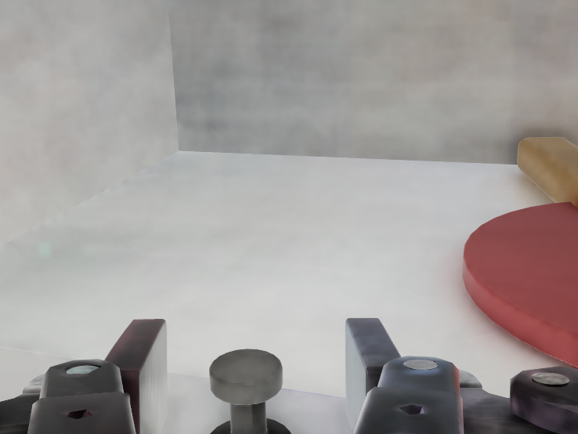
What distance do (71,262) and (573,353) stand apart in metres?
0.197

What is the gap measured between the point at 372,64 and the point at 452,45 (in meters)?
0.048

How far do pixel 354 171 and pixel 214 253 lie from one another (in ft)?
0.480

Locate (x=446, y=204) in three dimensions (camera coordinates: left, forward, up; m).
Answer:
(-0.078, 0.372, 0.006)

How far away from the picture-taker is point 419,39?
438 mm

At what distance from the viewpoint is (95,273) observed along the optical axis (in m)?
0.299

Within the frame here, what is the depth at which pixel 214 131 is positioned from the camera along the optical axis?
493mm

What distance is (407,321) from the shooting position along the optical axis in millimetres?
250

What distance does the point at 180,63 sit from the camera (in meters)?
0.486

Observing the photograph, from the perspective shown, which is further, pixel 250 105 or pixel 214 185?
pixel 250 105

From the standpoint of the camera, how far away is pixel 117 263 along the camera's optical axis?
308mm

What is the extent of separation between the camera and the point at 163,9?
0.469 m

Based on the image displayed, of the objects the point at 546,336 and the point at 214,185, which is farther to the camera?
the point at 214,185

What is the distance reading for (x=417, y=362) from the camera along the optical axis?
0.117 m

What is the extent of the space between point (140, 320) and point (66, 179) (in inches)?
9.46

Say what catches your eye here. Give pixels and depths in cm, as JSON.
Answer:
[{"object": "dark grey knob", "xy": [244, 381], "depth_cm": 15.6}]

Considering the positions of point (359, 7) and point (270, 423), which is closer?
point (270, 423)

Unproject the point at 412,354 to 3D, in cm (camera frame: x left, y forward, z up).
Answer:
(-3.7, 22.9, -4.2)
